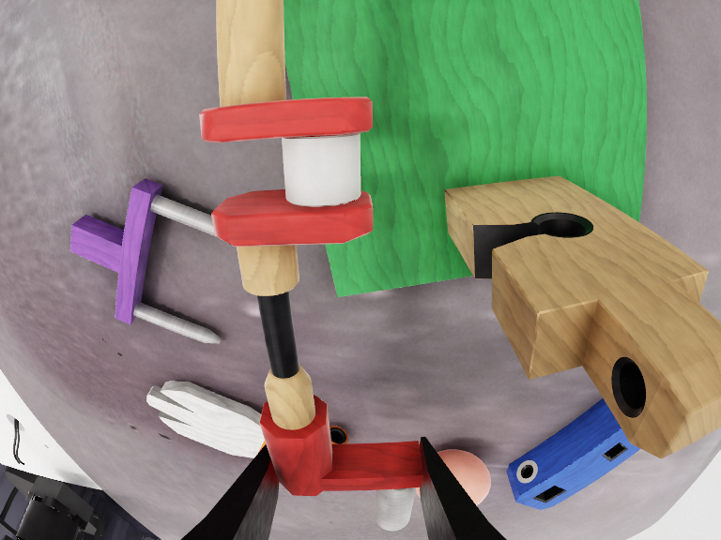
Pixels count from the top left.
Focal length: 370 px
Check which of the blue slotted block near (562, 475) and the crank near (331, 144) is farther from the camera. the blue slotted block
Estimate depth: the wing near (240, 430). approximately 186 millimetres
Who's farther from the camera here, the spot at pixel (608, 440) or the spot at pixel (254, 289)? the spot at pixel (608, 440)
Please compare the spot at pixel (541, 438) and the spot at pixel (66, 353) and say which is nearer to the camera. the spot at pixel (66, 353)
